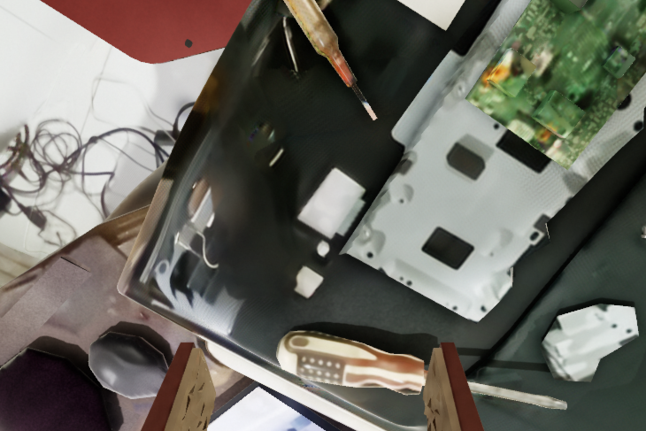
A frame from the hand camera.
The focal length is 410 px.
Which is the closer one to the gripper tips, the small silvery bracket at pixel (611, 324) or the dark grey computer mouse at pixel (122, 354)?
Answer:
small silvery bracket
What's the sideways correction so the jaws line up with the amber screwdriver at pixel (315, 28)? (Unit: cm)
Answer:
0.7 to the left
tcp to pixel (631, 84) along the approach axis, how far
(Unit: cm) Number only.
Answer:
17.2
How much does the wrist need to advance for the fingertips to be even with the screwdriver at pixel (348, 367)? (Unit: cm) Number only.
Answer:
10.1
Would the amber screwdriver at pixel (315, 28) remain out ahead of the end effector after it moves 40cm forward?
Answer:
no
